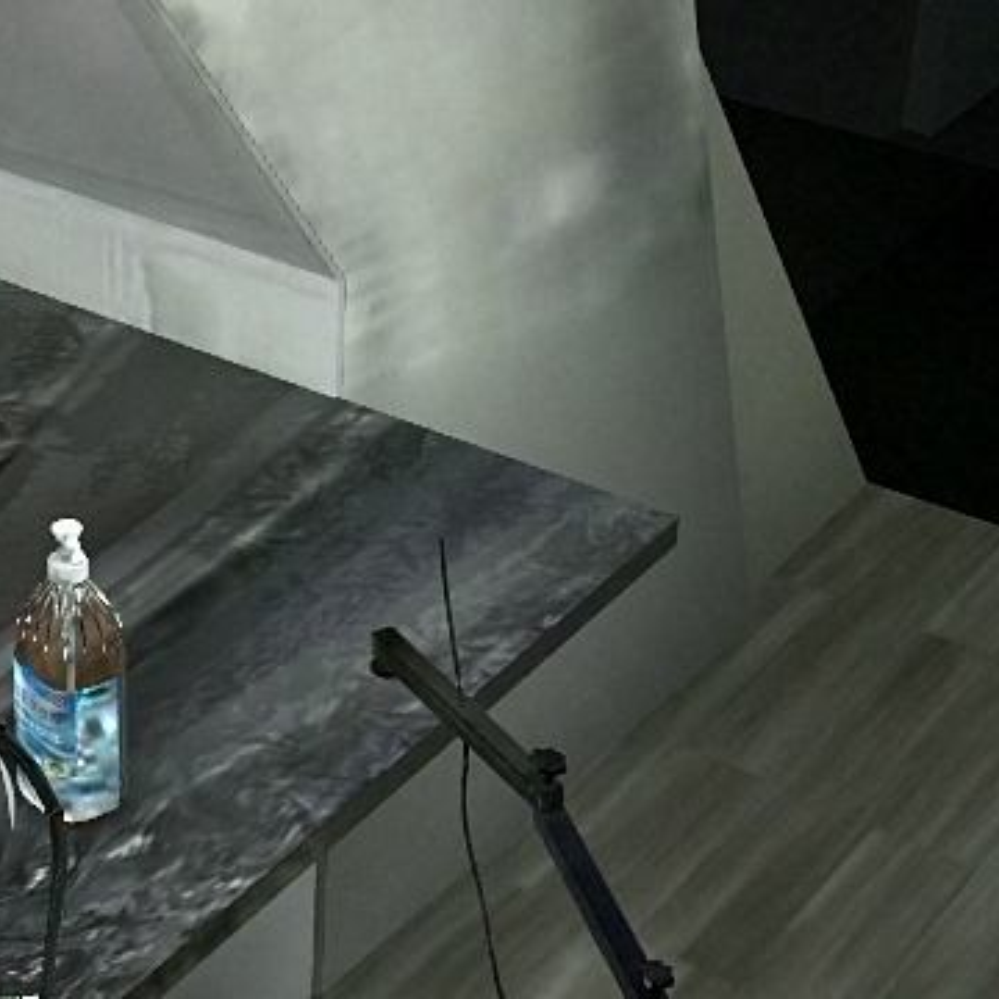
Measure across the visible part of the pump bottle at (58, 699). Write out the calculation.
Physical size ≈ 10.8 cm
Endpoints: (14, 699), (124, 699)
Apparent size = 124 − 14 = 110 px
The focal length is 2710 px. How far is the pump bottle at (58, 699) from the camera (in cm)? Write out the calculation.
Depth = focal length × physical size ÷ apparent size = 2710 × 10.8 ÷ 110 = 266.1 cm
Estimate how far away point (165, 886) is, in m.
2.544
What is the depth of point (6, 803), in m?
1.712
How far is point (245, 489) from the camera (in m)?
3.190
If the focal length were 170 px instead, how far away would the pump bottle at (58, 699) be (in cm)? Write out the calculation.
Depth = focal length × physical size ÷ apparent size = 170 × 10.8 ÷ 110 = 16.7 cm
